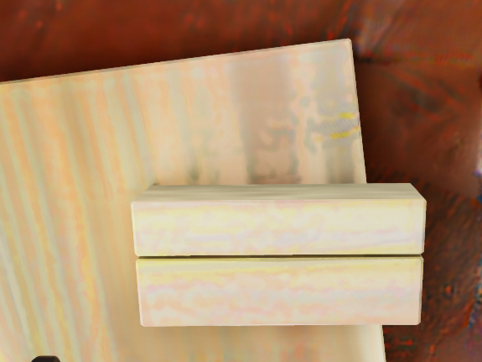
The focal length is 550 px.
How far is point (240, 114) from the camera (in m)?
0.149
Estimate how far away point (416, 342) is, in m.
0.186
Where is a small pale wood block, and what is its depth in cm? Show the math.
Position in the image: (205, 261)
Edge pixels: (137, 255), (419, 253)
Span in pixels = √((419 − 137)² + (255 − 253)²) = 282 px
Physical span ≈ 7.2 cm
Depth = focal length × physical span / span in pixels = 550 × 7.2 / 282 = 14.0 cm
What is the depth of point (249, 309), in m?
0.143
